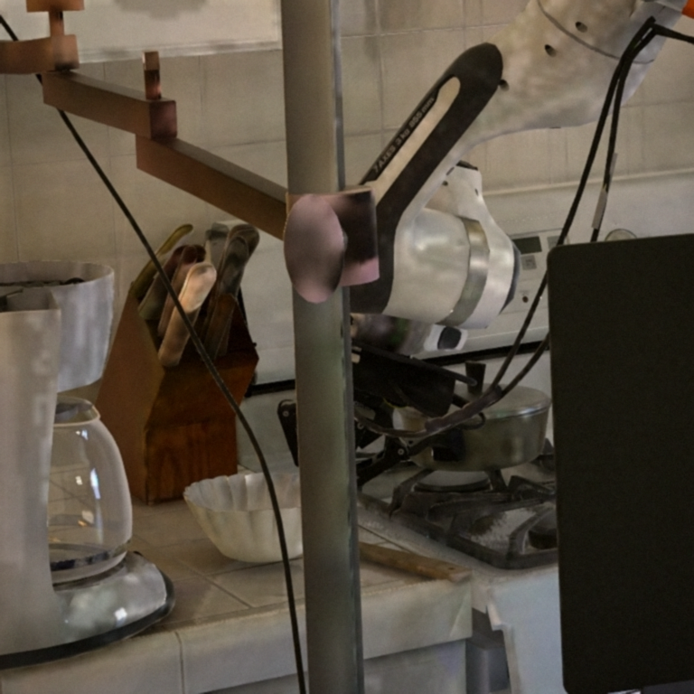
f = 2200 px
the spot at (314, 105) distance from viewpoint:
4 feet
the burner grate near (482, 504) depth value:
7 feet
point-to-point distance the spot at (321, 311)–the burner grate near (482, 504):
4 feet
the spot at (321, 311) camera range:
4 feet
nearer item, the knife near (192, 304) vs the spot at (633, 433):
the spot at (633, 433)
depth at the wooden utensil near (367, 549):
7 feet
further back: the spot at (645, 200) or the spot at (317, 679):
the spot at (645, 200)
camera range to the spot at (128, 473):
7 feet
